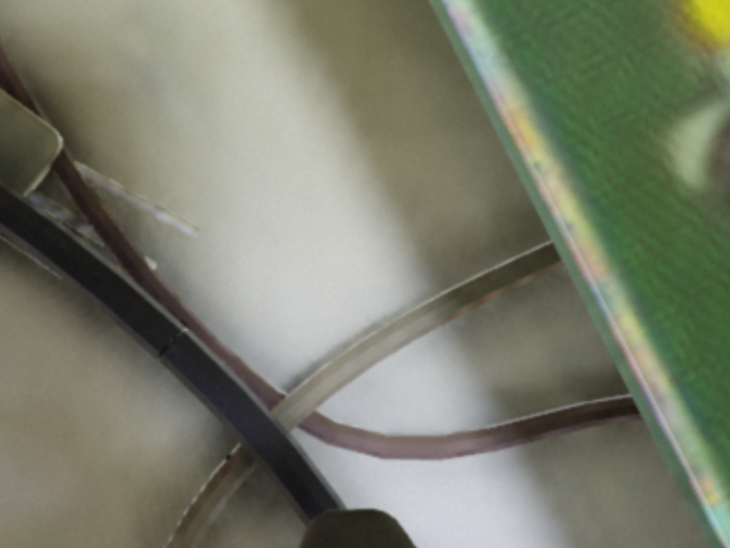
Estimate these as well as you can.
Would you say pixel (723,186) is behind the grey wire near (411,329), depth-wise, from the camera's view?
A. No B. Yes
A

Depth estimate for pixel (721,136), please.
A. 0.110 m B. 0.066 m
A

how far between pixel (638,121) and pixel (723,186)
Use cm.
0.6 cm

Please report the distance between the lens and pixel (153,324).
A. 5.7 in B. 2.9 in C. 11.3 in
A

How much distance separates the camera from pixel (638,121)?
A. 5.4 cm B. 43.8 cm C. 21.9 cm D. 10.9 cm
D

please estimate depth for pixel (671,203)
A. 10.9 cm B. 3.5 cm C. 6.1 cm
A

